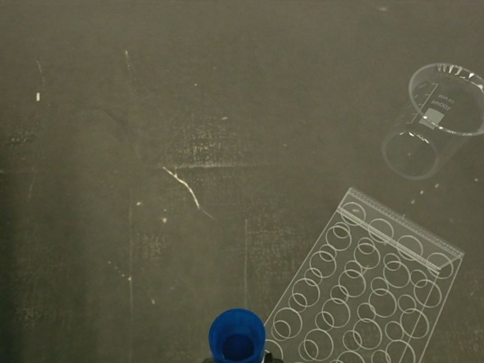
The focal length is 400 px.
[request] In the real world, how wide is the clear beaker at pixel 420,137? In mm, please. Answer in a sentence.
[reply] I'd put it at 53 millimeters.
